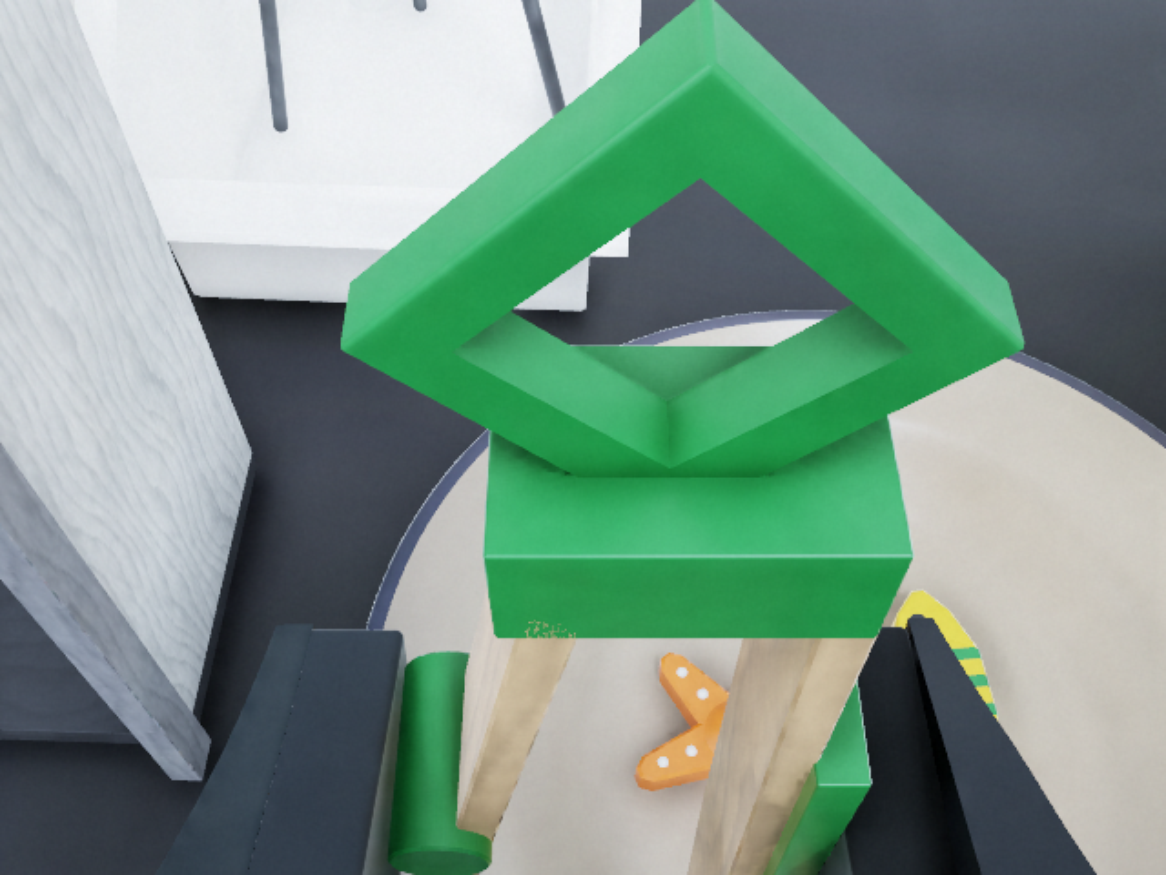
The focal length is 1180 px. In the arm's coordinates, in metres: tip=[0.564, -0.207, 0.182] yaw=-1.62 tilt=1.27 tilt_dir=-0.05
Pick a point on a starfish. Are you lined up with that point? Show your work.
Starfish: at (653, 773)
Spot straight below the gripper: below the image
Error right in the image: about 0.014 m
Error up in the image: about 0.036 m
Image right, in the arm's axes = (cos(yaw), sin(yaw)) = (cos(-1.62), sin(-1.62)) = (-0.049, -0.999)
Image up, in the arm's axes = (-sin(yaw), cos(yaw)) = (0.999, -0.049)
Move = error right * image right + error up * image up = 0.014 * (-0.049, -0.999) + 0.036 * (0.999, -0.049) = (0.035, -0.016) m
New position = tip + move = (0.564, -0.207) + (0.035, -0.016) = (0.599, -0.223) m
Length of the move = sqrt(0.035^2 + (-0.016)^2) = 0.038 m
Lined up (within 0.02 m)? 0.038 >= 0.02, so no
